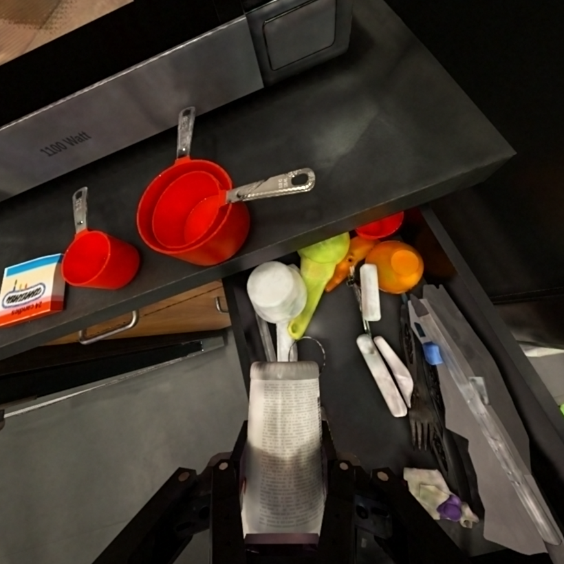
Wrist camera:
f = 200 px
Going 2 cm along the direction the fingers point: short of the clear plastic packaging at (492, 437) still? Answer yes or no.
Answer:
Yes.
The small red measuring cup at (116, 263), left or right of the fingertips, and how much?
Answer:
Left 16.0 cm.
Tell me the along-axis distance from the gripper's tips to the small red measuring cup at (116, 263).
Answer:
1.9 cm.
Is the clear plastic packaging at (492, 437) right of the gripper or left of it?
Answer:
Right.
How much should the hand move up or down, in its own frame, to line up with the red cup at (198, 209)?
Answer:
Up 19.1 cm.
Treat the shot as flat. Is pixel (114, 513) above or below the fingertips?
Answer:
Below.
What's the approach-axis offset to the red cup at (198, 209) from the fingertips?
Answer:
3.4 cm.
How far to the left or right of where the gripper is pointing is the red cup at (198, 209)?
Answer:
Left 9.2 cm.
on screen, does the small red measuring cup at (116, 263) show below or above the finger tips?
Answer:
Above.
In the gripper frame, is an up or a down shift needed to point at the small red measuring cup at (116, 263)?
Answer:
Up.
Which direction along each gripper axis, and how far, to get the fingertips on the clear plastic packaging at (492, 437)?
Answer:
Right 20.3 cm / down 3.6 cm / forward 5.0 cm.
